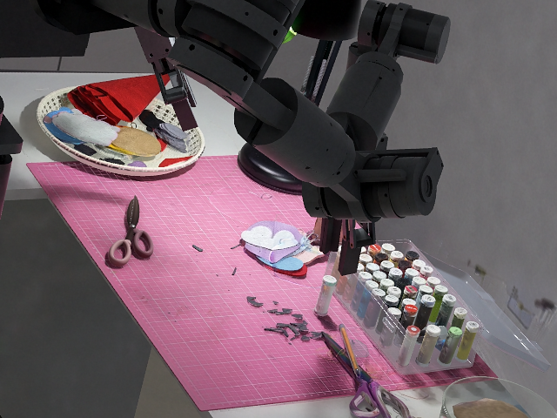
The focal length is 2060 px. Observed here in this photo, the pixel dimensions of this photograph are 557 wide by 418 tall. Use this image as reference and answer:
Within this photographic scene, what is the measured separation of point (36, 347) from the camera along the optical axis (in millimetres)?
3410

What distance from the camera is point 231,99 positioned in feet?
6.702

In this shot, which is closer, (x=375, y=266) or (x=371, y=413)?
(x=371, y=413)

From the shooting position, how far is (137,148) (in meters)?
3.062

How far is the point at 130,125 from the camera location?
315.7cm

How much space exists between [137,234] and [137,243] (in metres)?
0.022

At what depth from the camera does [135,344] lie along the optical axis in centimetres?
350.9

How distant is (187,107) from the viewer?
287.4 cm

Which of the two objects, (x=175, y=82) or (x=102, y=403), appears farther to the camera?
(x=102, y=403)

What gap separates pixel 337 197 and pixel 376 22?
12.57 inches

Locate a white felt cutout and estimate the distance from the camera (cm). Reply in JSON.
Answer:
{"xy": [93, 129], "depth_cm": 307.2}

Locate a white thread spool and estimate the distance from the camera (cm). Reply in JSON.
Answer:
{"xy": [328, 281], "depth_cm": 278.8}

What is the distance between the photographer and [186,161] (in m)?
3.057

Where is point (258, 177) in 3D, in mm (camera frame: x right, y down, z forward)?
(-31, -48, 3097)

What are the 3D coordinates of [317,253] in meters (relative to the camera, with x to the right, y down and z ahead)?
(0.055, 0.064, 2.936)

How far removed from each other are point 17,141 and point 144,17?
443 millimetres

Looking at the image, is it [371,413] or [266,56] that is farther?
[371,413]

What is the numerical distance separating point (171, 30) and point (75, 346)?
59.46 inches

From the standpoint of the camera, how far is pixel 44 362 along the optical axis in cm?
343.7
